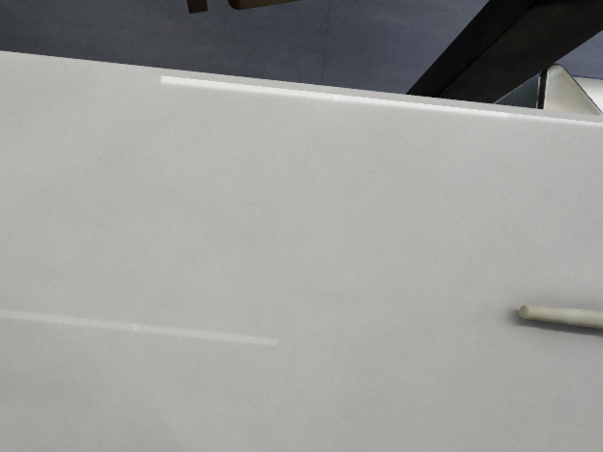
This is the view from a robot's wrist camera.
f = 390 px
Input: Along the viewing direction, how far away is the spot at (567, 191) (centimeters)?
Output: 11.2 cm
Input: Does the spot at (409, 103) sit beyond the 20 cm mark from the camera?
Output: nope
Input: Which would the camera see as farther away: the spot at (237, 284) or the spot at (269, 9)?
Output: the spot at (269, 9)
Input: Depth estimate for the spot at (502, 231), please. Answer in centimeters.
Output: 10.7 cm
